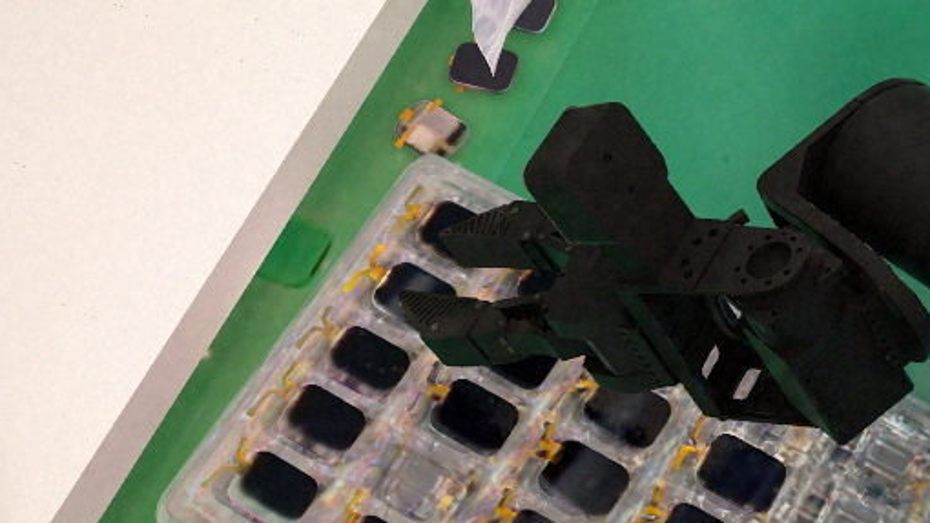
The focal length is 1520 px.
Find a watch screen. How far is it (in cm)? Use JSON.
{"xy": [323, 412], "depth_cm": 87.2}
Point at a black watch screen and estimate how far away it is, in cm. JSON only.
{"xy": [429, 285], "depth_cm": 90.6}
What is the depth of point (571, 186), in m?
0.627
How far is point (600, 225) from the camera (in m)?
0.637
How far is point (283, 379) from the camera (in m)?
0.881
